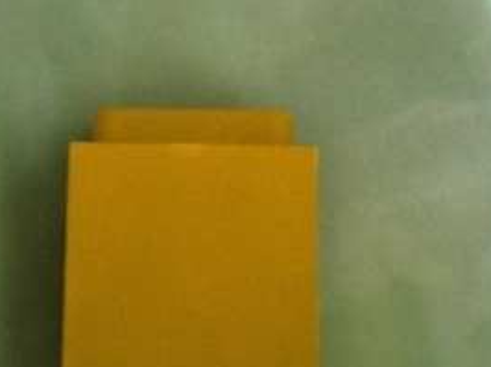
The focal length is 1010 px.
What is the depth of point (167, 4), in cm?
16.4
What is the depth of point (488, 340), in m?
0.153
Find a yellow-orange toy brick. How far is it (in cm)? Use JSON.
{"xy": [222, 253], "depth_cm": 12.6}
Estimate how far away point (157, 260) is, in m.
0.126
